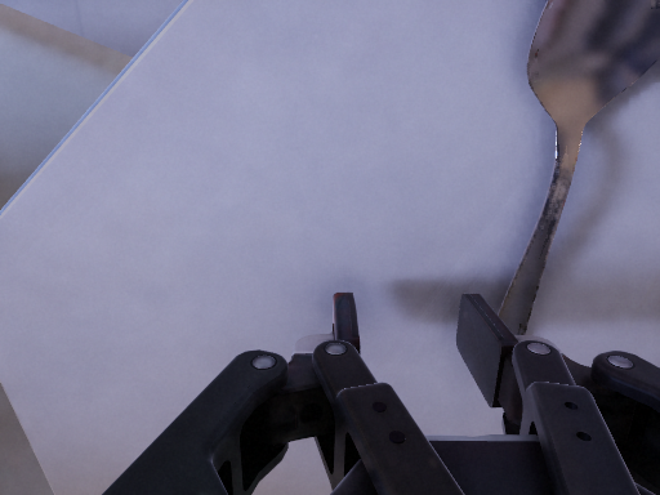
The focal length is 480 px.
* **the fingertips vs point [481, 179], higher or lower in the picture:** lower
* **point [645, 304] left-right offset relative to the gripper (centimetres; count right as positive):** 9.3
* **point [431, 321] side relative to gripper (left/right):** right
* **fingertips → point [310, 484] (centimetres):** 12.6
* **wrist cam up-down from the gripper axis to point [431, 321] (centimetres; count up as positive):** -0.8
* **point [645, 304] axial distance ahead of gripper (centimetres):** 0.7
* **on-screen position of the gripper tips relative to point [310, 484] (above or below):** above
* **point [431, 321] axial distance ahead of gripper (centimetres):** 1.0
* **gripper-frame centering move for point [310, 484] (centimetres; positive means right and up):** -3.6, -11.5
